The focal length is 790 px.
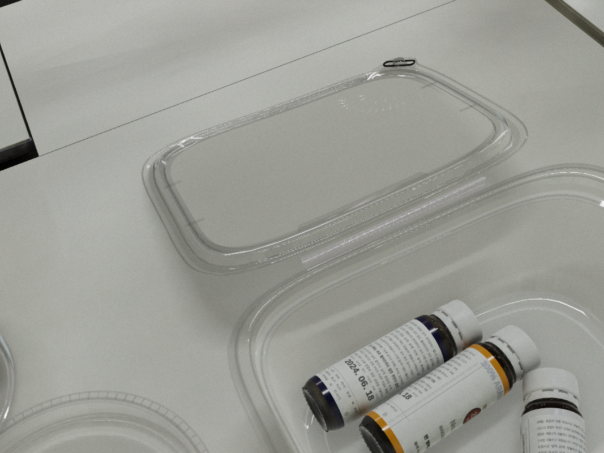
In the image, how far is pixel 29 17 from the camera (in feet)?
1.848

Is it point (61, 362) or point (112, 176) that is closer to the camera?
point (61, 362)

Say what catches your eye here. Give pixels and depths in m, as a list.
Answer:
- bottle (453,407): 0.310 m

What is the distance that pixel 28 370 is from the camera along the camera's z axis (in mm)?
370

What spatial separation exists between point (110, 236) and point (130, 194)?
0.030 meters

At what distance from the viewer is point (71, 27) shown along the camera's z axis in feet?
1.802

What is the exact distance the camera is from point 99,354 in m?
0.371

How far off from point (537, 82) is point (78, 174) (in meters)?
0.271

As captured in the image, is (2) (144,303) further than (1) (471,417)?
Yes

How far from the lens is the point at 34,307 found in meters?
0.394

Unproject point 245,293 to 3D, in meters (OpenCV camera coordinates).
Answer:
(-0.028, 0.032, 0.386)

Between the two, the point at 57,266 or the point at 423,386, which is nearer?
the point at 423,386

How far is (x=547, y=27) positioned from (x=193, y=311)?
0.938 feet

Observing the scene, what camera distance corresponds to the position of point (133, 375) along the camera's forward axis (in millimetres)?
362

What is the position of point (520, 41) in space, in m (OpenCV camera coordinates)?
(0.135, -0.114, 0.487)

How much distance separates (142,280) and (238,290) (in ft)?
0.166

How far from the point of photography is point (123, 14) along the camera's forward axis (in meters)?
0.553

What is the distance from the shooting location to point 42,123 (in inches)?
19.12
